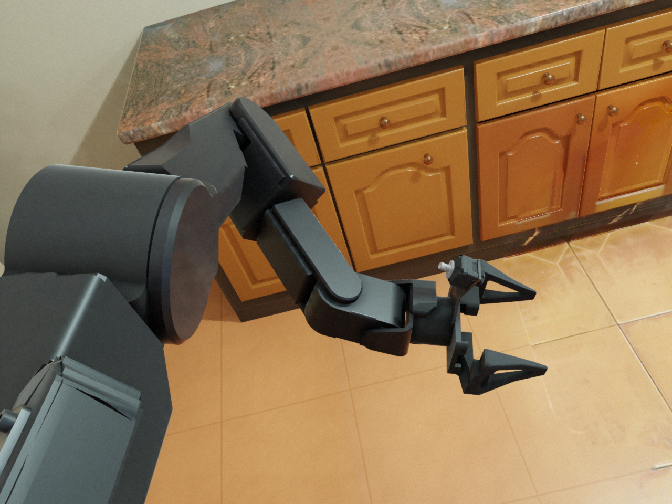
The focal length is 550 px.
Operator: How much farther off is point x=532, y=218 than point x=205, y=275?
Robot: My estimate is 143 cm.
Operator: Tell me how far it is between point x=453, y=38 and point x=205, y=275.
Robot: Roughly 113 cm in a straight line.
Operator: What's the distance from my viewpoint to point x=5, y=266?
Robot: The depth is 34 cm.
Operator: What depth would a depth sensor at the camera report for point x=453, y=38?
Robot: 134 cm, roughly.
